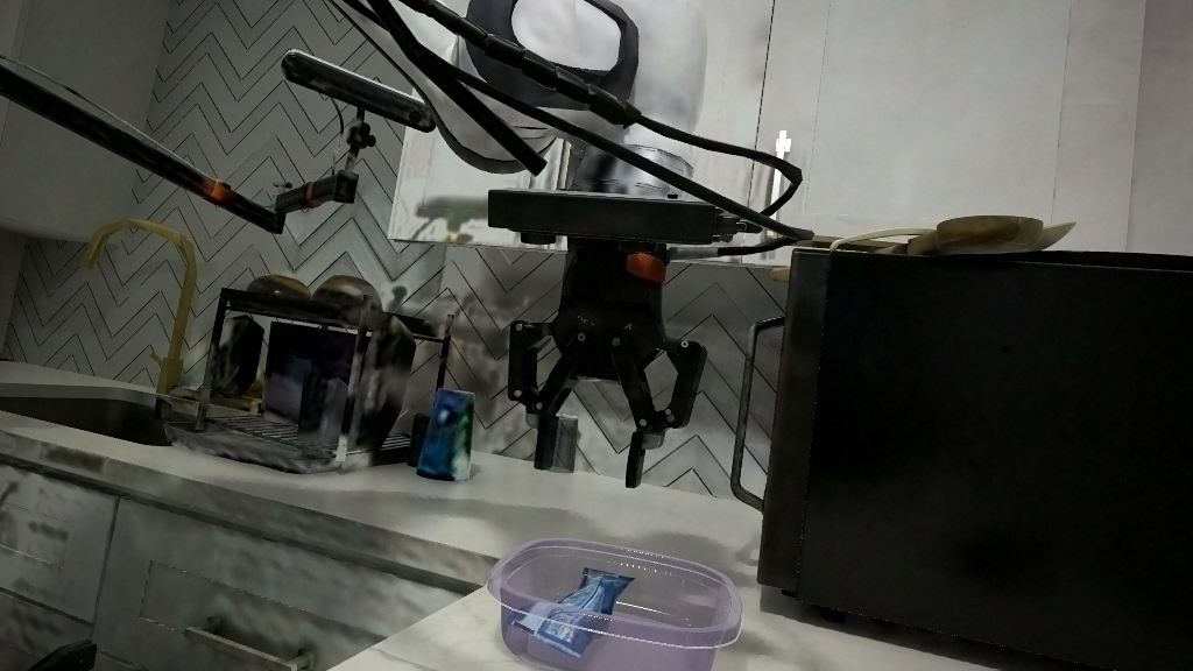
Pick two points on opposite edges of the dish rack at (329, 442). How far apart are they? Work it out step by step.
Physical size: about 24.6 cm
Edges: (287, 472), (327, 302)
Apparent size = sqrt((327 - 287)^2 + (472 - 302)^2) = 175 px
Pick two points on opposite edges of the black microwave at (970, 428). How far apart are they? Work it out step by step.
Physical size: about 30.4 cm
Edges: (958, 635), (980, 258)
Apparent size = sqrt((980 - 958)^2 + (635 - 258)^2) = 378 px
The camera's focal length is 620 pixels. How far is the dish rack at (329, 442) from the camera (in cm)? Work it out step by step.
Depth = focal length * physical size / apparent size = 620 * 24.6 / 175 = 87.2 cm
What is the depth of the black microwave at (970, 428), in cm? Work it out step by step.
Depth = focal length * physical size / apparent size = 620 * 30.4 / 378 = 49.9 cm
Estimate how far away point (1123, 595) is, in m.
0.464
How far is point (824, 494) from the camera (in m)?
0.532
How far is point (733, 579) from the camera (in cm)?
64.1
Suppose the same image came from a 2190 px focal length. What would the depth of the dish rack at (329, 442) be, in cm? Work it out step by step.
Depth = focal length * physical size / apparent size = 2190 * 24.6 / 175 = 307.9 cm
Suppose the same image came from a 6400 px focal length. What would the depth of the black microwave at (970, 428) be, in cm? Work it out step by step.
Depth = focal length * physical size / apparent size = 6400 * 30.4 / 378 = 514.7 cm
